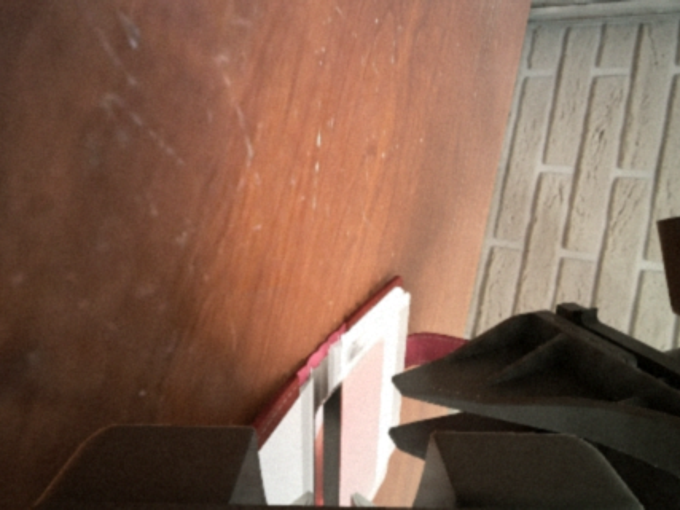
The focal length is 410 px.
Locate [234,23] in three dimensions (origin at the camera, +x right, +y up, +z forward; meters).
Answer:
(-0.022, 0.048, 0.085)

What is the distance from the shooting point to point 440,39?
0.714 feet

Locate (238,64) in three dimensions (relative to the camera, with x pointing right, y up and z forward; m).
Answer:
(-0.022, 0.041, 0.087)

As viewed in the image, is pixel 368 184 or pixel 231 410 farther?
pixel 368 184

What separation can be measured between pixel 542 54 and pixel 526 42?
0.110 ft

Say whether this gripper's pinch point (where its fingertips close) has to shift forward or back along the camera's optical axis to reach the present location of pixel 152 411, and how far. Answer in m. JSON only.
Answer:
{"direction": "back", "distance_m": 0.062}

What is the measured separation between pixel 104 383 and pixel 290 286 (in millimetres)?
59

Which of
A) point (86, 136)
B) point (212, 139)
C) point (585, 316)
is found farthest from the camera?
point (585, 316)

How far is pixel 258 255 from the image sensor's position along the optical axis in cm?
10.6

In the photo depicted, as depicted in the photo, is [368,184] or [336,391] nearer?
[336,391]

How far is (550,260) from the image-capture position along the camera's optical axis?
0.582 m

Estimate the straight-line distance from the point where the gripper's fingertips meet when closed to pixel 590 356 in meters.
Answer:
0.121

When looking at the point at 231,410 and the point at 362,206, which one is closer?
the point at 231,410

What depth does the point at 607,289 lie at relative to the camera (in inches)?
21.60

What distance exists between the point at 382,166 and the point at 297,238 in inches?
2.74

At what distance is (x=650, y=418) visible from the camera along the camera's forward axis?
13.9 centimetres

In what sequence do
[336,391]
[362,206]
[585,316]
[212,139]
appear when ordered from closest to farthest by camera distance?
[212,139] < [336,391] < [362,206] < [585,316]

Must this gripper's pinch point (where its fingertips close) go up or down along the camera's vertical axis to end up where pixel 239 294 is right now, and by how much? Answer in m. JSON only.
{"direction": "up", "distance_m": 0.078}

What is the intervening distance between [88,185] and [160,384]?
0.042m

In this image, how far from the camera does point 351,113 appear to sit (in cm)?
13.9

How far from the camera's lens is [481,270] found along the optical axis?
2.027 ft

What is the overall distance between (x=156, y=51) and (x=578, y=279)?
61.4cm

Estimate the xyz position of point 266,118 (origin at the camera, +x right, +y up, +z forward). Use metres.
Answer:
(-0.018, 0.033, 0.099)

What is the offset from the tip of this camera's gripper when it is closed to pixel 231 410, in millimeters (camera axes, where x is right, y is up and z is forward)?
(-26, 47, -37)

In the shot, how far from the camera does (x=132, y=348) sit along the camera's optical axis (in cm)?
7.6

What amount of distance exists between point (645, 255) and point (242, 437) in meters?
0.638

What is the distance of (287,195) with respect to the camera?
11.3cm
